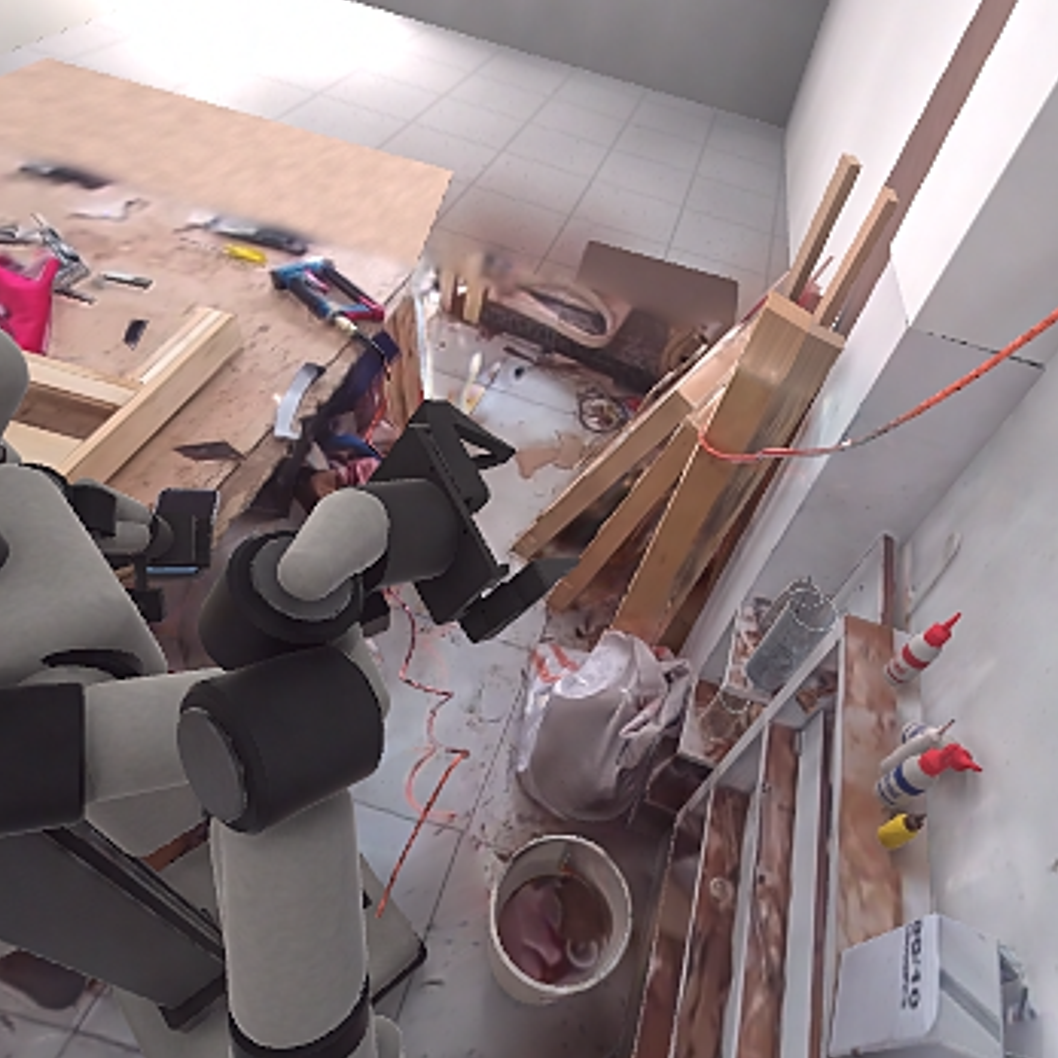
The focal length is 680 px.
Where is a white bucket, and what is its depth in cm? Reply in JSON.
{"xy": [538, 946], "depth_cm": 143.3}
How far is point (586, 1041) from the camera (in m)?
1.513
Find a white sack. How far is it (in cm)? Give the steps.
Location: (568, 733)
Edge pixels: (609, 628), (609, 819)
Span in the image = 819 - 628 = 191 px
True span ≈ 48.6 cm
Depth = focal length * true span / span in the image = 680 * 48.6 / 191 = 173.0 cm
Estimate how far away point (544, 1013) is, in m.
1.529
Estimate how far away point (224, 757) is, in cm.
24.7
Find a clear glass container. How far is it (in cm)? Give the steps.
Location: (775, 644)
Edge pixels: (759, 688), (823, 595)
Span in the image = sqrt((823 - 759)^2 + (688 - 595)^2) = 113 px
True span ≈ 20.3 cm
Depth = focal length * true span / span in the image = 680 * 20.3 / 113 = 122.2 cm
